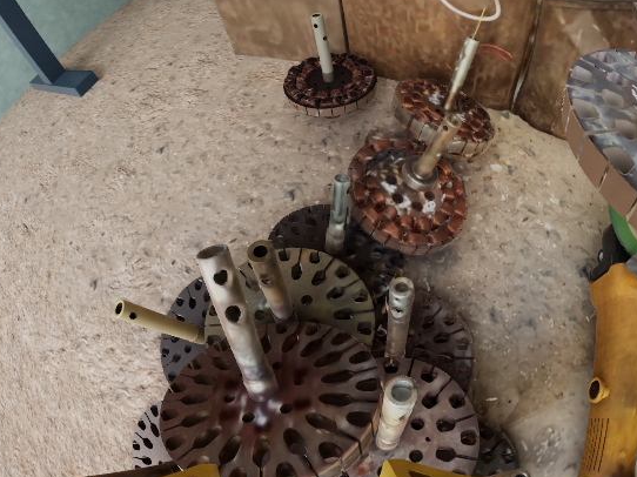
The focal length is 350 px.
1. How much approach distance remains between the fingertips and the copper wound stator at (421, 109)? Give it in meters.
0.319 metres more.
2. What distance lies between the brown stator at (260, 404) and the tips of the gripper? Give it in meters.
Looks like 0.109 metres.
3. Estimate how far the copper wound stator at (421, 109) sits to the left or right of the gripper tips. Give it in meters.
Approximately 0.151 metres right.
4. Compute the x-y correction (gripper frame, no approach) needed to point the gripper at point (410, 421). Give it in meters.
Go 0.088 metres right and 0.104 metres down.
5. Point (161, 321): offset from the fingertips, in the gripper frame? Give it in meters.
Move the gripper 0.109 metres left, 0.059 metres down and 0.186 metres forward.
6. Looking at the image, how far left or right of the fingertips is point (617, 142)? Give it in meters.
That's 0.132 metres right.
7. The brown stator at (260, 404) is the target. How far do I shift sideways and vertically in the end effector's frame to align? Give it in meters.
Move 0.018 metres left and 0.058 metres down.
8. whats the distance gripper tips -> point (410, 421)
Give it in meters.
Distance is 0.177 metres.
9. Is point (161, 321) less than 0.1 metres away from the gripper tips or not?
No.
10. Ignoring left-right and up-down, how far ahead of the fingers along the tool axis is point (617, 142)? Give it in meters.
Roughly 0.037 metres.
